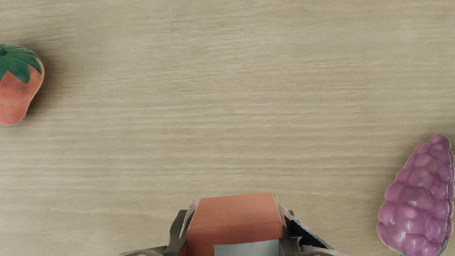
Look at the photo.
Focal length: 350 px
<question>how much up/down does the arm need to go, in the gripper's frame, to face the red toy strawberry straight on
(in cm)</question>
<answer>up: 6 cm</answer>
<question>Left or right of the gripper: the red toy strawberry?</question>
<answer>left</answer>
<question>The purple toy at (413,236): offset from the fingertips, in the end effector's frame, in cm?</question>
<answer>right: 10 cm, down: 3 cm, forward: 8 cm</answer>
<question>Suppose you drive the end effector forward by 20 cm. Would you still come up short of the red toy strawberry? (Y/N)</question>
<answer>N</answer>
